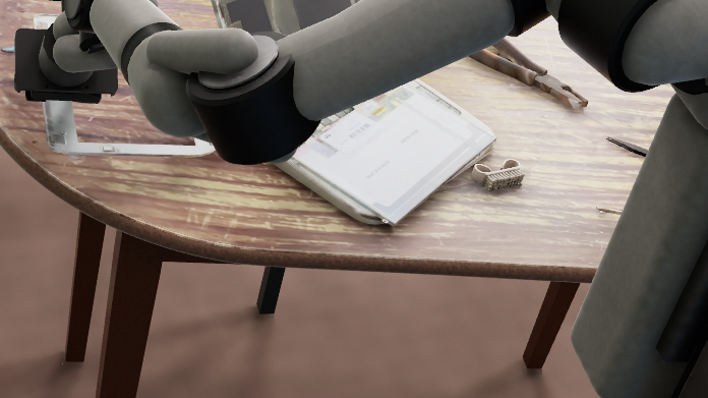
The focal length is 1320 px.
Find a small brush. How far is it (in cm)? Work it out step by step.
Location: (506, 181)
Opposite edges: (472, 180), (520, 171)
Apparent size = sqrt((520 - 472)**2 + (180 - 171)**2) = 49 px
Physical size ~ 5.9 cm
Distance = focal length * physical size / apparent size = 1320 * 5.9 / 49 = 158.9 cm
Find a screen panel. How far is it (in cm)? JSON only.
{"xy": [392, 163], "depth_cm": 148.0}
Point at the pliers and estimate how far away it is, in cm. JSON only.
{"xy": [489, 59], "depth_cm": 173.0}
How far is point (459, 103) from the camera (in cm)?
165.4
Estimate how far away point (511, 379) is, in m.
2.357
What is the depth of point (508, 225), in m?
1.470
